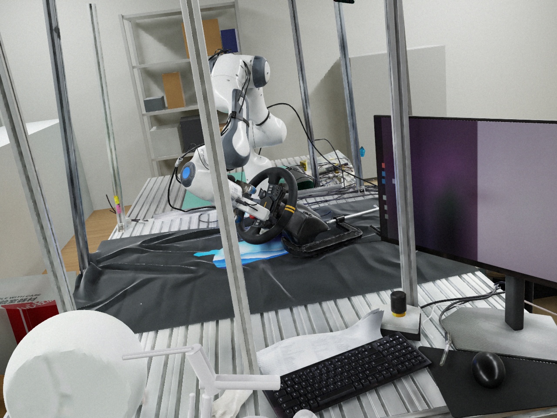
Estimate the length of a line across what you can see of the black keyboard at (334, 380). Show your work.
Actual size ≈ 33.4 cm
Edges: (270, 405), (417, 349)
Apparent size = sqrt((417 - 270)^2 + (405 - 349)^2) = 157 px
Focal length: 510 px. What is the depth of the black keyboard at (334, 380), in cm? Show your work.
Distance from the camera = focal length * actual size / apparent size = 510 * 33.4 / 157 = 108.5 cm
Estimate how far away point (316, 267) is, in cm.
156.9
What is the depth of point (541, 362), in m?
1.016
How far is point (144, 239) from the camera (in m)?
2.013
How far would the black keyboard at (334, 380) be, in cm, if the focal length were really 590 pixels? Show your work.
Distance from the camera = focal length * actual size / apparent size = 590 * 33.4 / 157 = 125.5 cm
